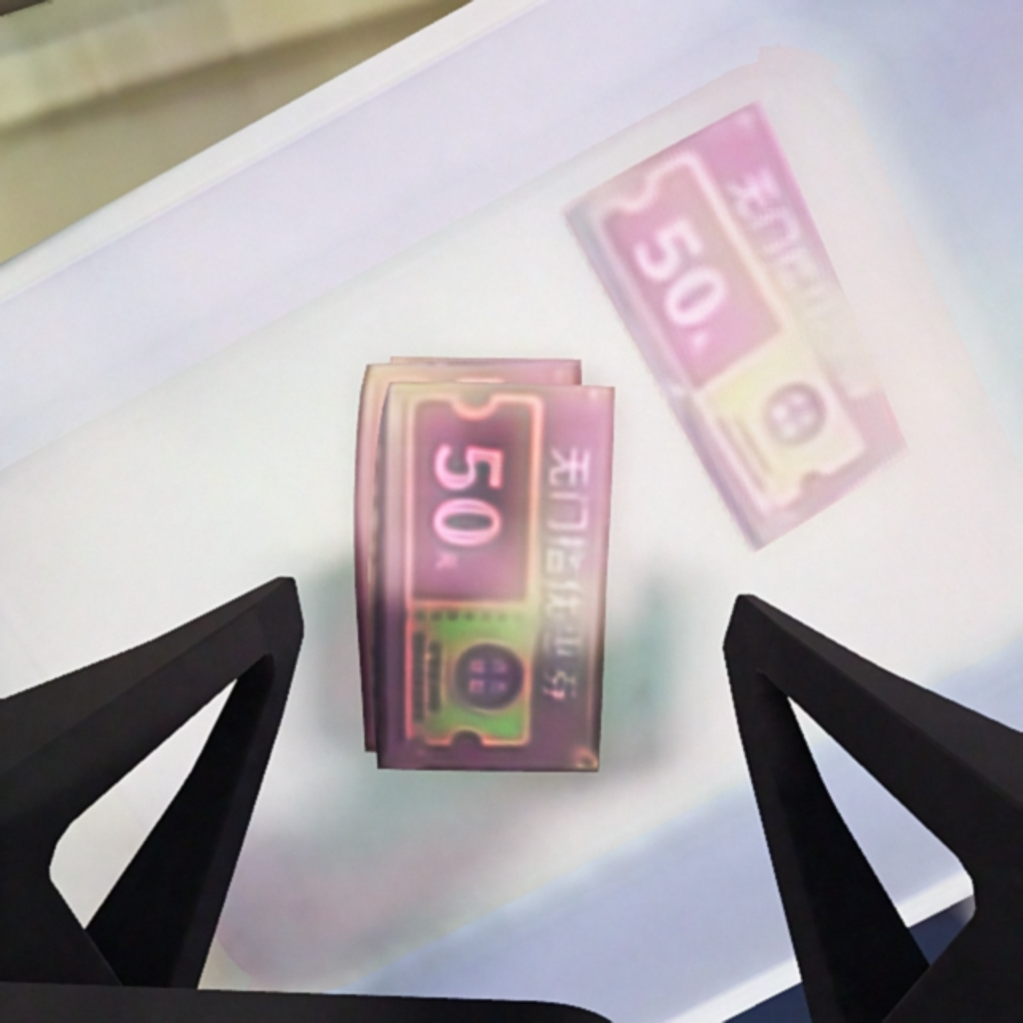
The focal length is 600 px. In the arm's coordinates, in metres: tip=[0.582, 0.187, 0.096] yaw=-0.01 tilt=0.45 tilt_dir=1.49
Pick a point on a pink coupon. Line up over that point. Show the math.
Pink coupon: pixel (684, 286)
Going straight down, the gripper lands at: (505, 547)
Gap right in the image: about 0.055 m
Gap up in the image: about 0.085 m
Image right, in the arm's axes = (cos(yaw), sin(yaw)) = (cos(-0.01), sin(-0.01)) = (1.000, -0.010)
Image up, in the arm's axes = (-sin(yaw), cos(yaw)) = (0.010, 1.000)
Move = gap right * image right + gap up * image up = 0.055 * (1.000, -0.010) + 0.085 * (0.010, 1.000) = (0.056, 0.084) m
Goal = tip + move = (0.582, 0.187) + (0.056, 0.084) = (0.638, 0.271) m
Length of the move = sqrt(0.056^2 + 0.084^2) = 0.101 m
Already lined up (within 0.02 m)? 0.101 >= 0.02, so no
